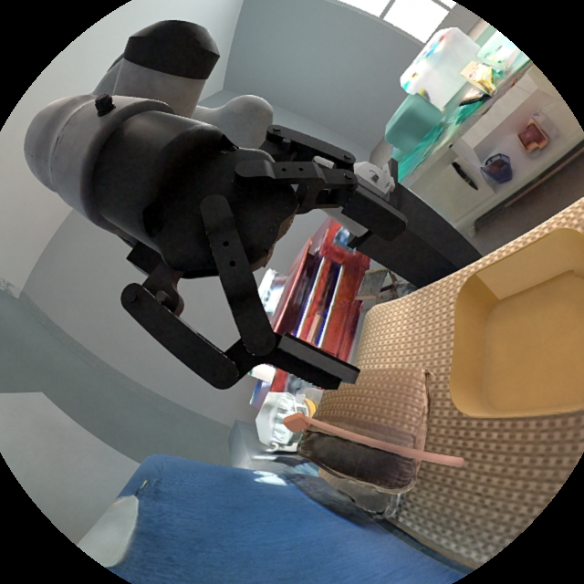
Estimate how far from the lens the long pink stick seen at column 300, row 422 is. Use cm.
38.1
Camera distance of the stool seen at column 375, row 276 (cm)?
110.7
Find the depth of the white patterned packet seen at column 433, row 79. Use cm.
42.5
